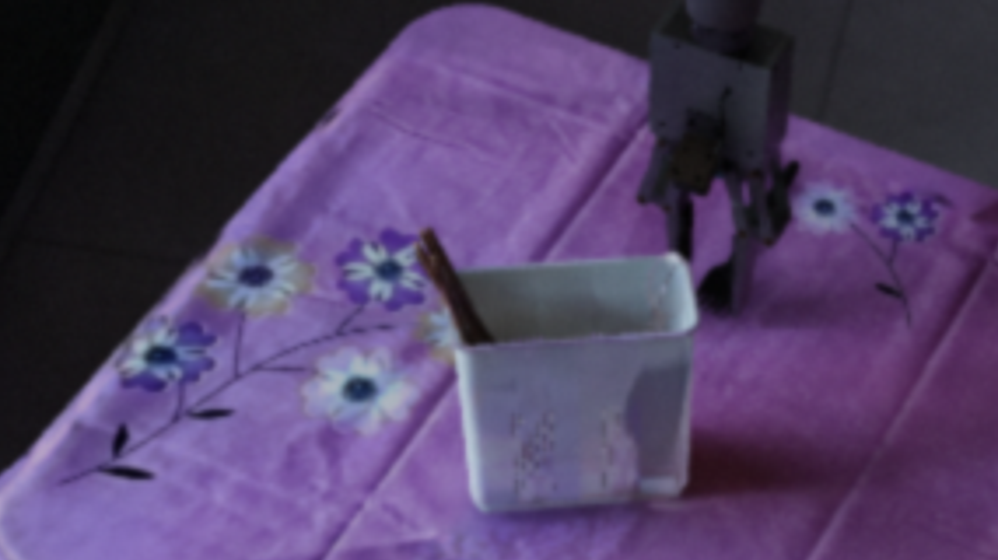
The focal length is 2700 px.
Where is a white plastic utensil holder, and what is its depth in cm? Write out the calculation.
Position in the image: (632, 362)
Edges: (458, 391), (693, 375)
Span in pixels = sqrt((693 - 458)^2 + (391 - 375)^2) = 236 px
True span: about 14.3 cm
Depth = focal length * true span / span in pixels = 2700 * 14.3 / 236 = 163.6 cm
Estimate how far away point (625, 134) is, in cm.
196.5
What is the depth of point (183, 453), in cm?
175.3
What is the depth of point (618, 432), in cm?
169.7
